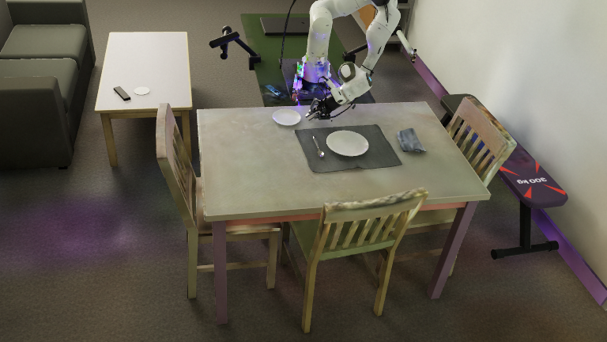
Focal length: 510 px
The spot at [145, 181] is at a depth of 319 centimeters.
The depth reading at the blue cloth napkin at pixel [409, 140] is 239 centimeters.
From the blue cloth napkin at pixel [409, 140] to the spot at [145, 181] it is 171 centimeters.
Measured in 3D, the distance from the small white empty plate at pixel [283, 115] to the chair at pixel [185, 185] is 59 centimeters.
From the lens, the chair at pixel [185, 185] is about 238 centimeters away.
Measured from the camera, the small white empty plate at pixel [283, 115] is 253 centimeters away.
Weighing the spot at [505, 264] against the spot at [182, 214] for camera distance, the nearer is the spot at [182, 214].
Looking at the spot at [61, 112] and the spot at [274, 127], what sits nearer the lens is the spot at [274, 127].
